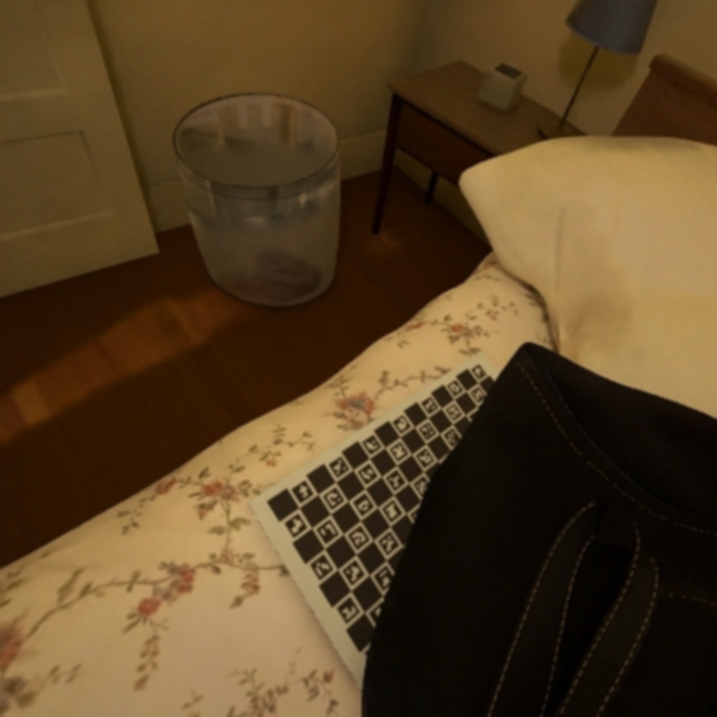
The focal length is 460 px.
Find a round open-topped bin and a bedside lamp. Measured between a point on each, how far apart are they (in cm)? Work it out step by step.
Round open-topped bin: pixel (245, 212), depth ≈ 115.6 cm
Bedside lamp: pixel (608, 32), depth ≈ 113.1 cm
Offset across the image ≈ 100.3 cm
Depth offset = 115.6 - 113.1 = 2.5 cm
Straight-line distance = √(offset across the image² + depth offset²) = √(100.3² + 2.5²) = 100.3 cm
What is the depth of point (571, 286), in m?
0.601
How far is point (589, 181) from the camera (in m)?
0.625
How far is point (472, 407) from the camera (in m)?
0.502
